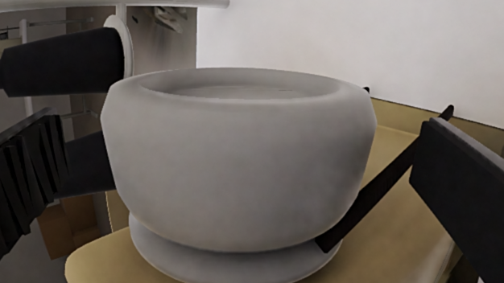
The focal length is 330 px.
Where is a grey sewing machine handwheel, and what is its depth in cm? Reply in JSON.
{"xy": [237, 144], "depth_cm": 5.8}
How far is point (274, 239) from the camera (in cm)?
6.8
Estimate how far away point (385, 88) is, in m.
0.248
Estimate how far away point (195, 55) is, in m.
1.643
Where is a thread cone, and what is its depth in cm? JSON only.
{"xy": [95, 57], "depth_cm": 24.5}
